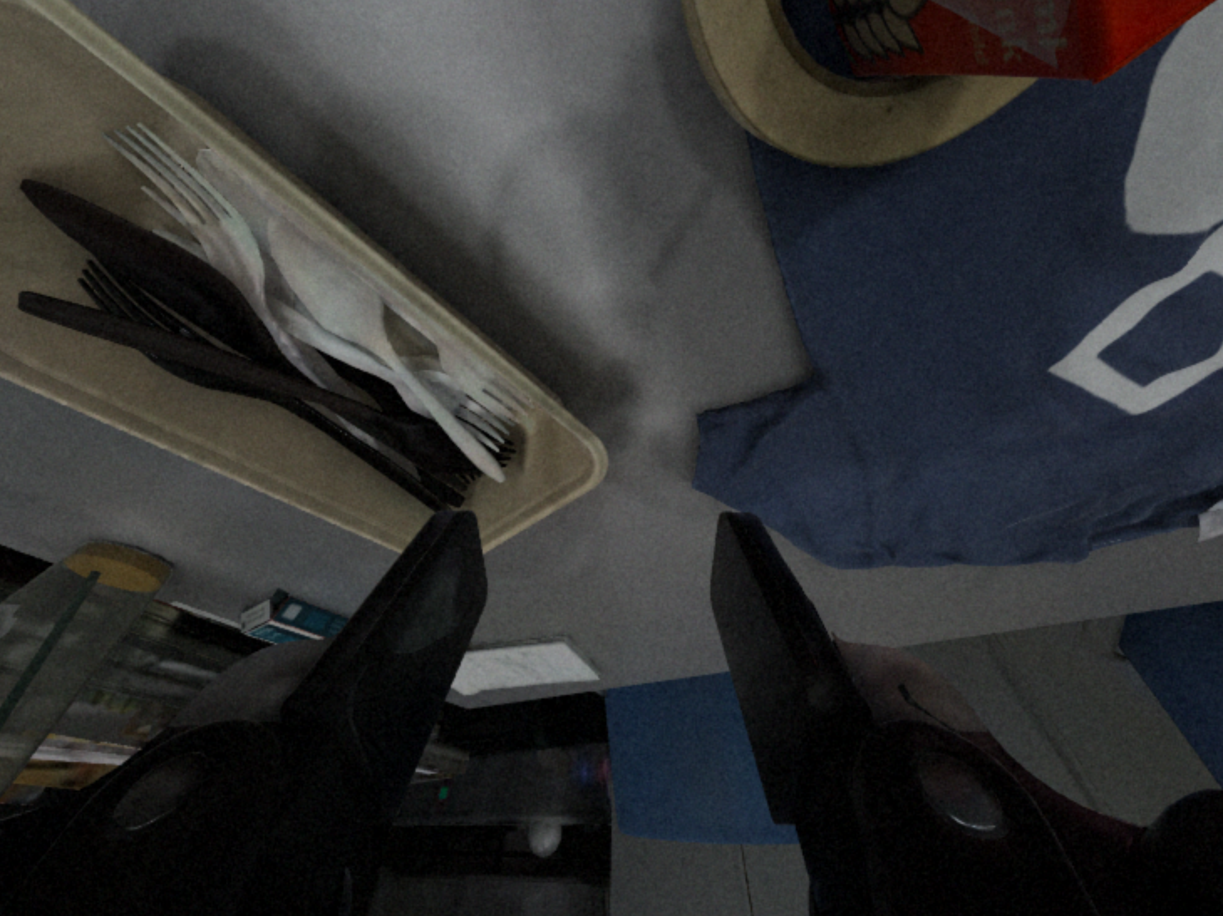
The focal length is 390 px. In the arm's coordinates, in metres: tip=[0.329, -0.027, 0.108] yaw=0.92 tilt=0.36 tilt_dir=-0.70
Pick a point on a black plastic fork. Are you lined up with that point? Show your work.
Black plastic fork: pixel (412, 439)
Going straight down, the gripper lands at: (615, 289)
Error right in the picture ≈ -0.100 m
Error up in the picture ≈ -0.061 m
Picture right, in the arm's axes = (cos(yaw), sin(yaw)) = (cos(0.92), sin(0.92)) = (0.606, 0.796)
Picture up, in the arm's axes = (-sin(yaw), cos(yaw)) = (-0.796, 0.606)
Move = error right * picture right + error up * picture up = -0.100 * (0.606, 0.796) + (-0.061) * (-0.796, 0.606) = (-0.012, -0.117) m
Goal = tip + move = (0.329, -0.027) + (-0.012, -0.117) = (0.317, -0.144) m
Distance to move = sqrt((-0.012)^2 + (-0.117)^2) = 0.118 m
Lined up (within 0.02 m)? 0.118 >= 0.02, so no
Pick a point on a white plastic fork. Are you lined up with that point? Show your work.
White plastic fork: pixel (228, 245)
Going straight down, the gripper lands at: (615, 289)
Error right in the picture ≈ -0.149 m
Error up in the picture ≈ 0.021 m
Picture right, in the arm's axes = (cos(yaw), sin(yaw)) = (cos(0.92), sin(0.92)) = (0.606, 0.796)
Picture up, in the arm's axes = (-sin(yaw), cos(yaw)) = (-0.796, 0.606)
Move = error right * picture right + error up * picture up = -0.149 * (0.606, 0.796) + 0.021 * (-0.796, 0.606) = (-0.107, -0.106) m
Goal = tip + move = (0.329, -0.027) + (-0.107, -0.106) = (0.222, -0.133) m
Distance to move = sqrt((-0.107)^2 + (-0.106)^2) = 0.151 m
Lined up (within 0.02 m)? 0.151 >= 0.02, so no
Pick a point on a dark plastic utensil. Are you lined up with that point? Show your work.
Dark plastic utensil: pixel (89, 223)
Going straight down, the gripper lands at: (615, 289)
Error right in the picture ≈ -0.178 m
Error up in the picture ≈ 0.033 m
Picture right, in the arm's axes = (cos(yaw), sin(yaw)) = (cos(0.92), sin(0.92)) = (0.606, 0.796)
Picture up, in the arm's axes = (-sin(yaw), cos(yaw)) = (-0.796, 0.606)
Move = error right * picture right + error up * picture up = -0.178 * (0.606, 0.796) + 0.033 * (-0.796, 0.606) = (-0.134, -0.122) m
Goal = tip + move = (0.329, -0.027) + (-0.134, -0.122) = (0.195, -0.149) m
Distance to move = sqrt((-0.134)^2 + (-0.122)^2) = 0.181 m
Lined up (within 0.02 m)? 0.181 >= 0.02, so no
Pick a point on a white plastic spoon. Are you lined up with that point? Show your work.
White plastic spoon: pixel (359, 322)
Going straight down, the gripper lands at: (615, 289)
Error right in the picture ≈ -0.107 m
Error up in the picture ≈ -0.006 m
Picture right, in the arm's axes = (cos(yaw), sin(yaw)) = (cos(0.92), sin(0.92)) = (0.606, 0.796)
Picture up, in the arm's axes = (-sin(yaw), cos(yaw)) = (-0.796, 0.606)
Move = error right * picture right + error up * picture up = -0.107 * (0.606, 0.796) + (-0.006) * (-0.796, 0.606) = (-0.060, -0.089) m
Goal = tip + move = (0.329, -0.027) + (-0.060, -0.089) = (0.269, -0.116) m
Distance to move = sqrt((-0.060)^2 + (-0.089)^2) = 0.107 m
Lined up (within 0.02 m)? 0.107 >= 0.02, so no
